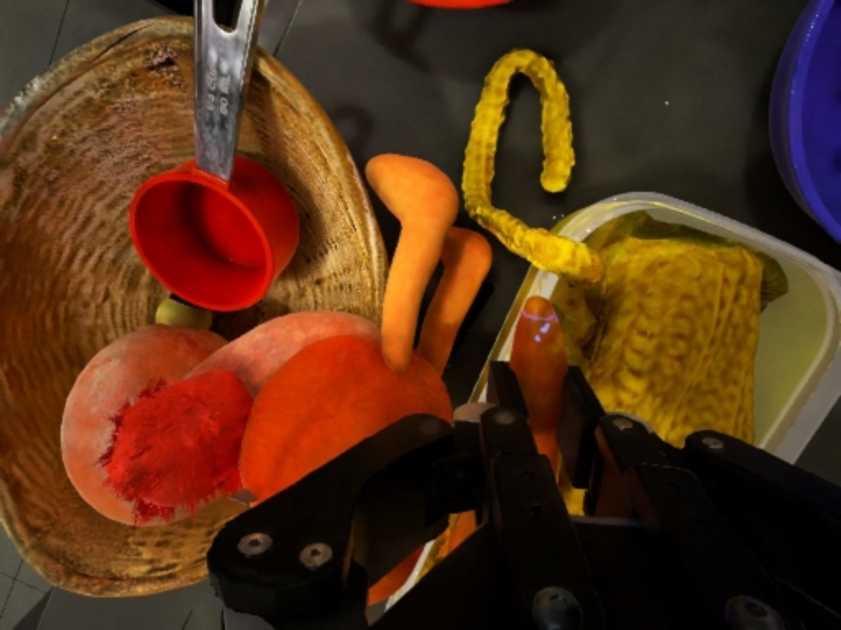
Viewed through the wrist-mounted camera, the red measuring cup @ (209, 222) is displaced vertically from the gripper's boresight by 0.047 m up.
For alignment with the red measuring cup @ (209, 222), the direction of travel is left.
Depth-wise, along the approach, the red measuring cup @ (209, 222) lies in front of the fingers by 0.071 m.
